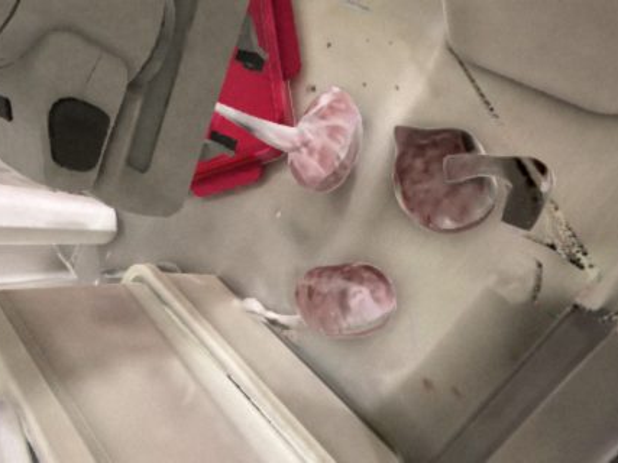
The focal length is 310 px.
- Depth to the surface at (472, 298), please. Tell me briefly.
- It's roughly 11.3 inches from the lens.
- Does the surface at (390, 224) sit beyond the 30 inches mark from the camera?
- no
- How much farther than the surface at (65, 447) is the surface at (565, 334) from the camera? Tell me briefly.
- Just about 4.2 inches.
- So how far away from us is the surface at (405, 67) in this picture? Tell me briefly.
- That's 12.5 inches.
- is the surface at (508, 278) behind the surface at (290, 220) depth-wise
- no
